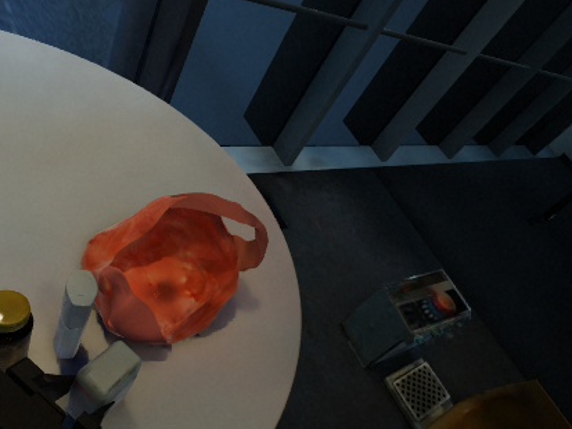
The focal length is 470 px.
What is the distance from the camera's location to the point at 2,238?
61.1cm

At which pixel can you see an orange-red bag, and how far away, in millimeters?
(164, 295), 660 millimeters

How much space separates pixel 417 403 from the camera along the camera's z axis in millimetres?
2122

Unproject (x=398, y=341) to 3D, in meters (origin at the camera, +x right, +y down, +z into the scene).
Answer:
(0.502, 0.572, 2.016)

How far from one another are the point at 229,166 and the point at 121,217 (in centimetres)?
27.1

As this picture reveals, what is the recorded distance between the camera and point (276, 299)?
754 mm

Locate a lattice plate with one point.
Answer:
(407, 389)

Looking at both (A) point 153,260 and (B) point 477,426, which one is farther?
(B) point 477,426

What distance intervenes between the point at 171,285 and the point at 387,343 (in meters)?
1.600

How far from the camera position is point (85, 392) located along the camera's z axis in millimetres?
441

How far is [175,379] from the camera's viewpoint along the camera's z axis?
0.581 metres

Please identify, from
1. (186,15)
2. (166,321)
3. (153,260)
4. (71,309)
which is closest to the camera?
(71,309)

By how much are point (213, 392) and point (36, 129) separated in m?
0.501

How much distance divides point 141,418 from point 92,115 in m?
0.545

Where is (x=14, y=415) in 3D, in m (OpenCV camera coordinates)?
(-0.181, 0.135, 0.302)

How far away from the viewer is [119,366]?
0.455 m

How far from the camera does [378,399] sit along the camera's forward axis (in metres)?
2.086

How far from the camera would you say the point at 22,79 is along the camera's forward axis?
0.831m

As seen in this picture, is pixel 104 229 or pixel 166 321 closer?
pixel 166 321
